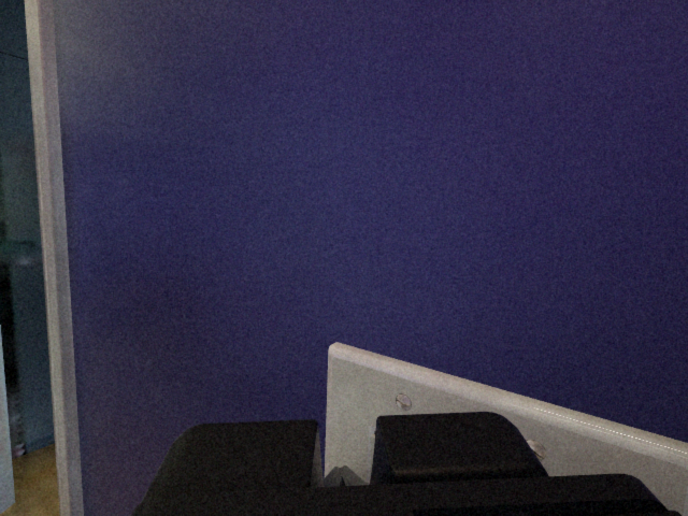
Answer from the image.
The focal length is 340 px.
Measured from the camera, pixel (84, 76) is 309 mm away.
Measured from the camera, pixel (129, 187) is 274 mm away.
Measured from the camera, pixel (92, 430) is 361 mm away.
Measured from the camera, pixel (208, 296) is 221 mm away.
